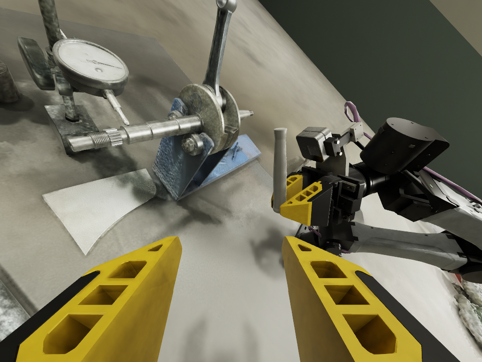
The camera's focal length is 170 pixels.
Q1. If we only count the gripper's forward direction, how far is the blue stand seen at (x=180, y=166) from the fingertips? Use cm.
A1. 19.4 centimetres

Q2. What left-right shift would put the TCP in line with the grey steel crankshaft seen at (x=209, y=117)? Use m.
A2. left: 0.035 metres

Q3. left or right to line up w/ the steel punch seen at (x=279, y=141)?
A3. right

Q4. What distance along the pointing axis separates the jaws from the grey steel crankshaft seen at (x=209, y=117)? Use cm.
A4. 16.4 centimetres

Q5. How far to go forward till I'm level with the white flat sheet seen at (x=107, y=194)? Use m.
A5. 0.172 metres

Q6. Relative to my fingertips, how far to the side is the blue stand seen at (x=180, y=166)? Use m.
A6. left: 0.101 metres

